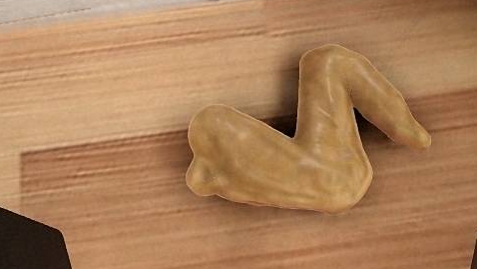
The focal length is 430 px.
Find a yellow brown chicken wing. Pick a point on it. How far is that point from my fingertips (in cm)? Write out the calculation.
Where the fingertips would meet: at (270, 255), depth ≈ 7.8 cm
Yellow brown chicken wing: at (323, 148), depth ≈ 12.6 cm
Forward = object depth − fingertip depth = 12.6 − 7.8 = 4.8 cm
Right of the fingertips ≈ 1.3 cm
Down from the fingertips ≈ -2.4 cm
Straight-line distance = √(forward² + right² + down²) = √(4.8² + 1.3² + (-2.4)²) = 5.5 cm
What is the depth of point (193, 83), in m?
0.15
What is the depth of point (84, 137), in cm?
14.7
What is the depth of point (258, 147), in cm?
12.2
